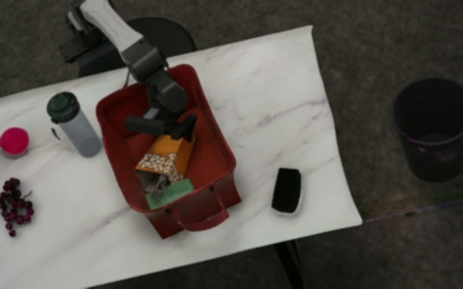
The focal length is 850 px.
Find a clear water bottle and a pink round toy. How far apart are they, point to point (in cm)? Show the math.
Clear water bottle: pixel (83, 131), depth ≈ 210.6 cm
Pink round toy: pixel (16, 143), depth ≈ 220.3 cm
Difference across the image ≈ 19.2 cm
Depth difference = 220.3 - 210.6 = 9.7 cm
Straight-line distance = sqrt(difference across the image^2 + depth difference^2) = sqrt(19.2^2 + 9.7^2) = 21.5 cm
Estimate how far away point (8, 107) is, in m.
2.360
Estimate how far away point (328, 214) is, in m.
1.934
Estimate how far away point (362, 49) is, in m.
3.096
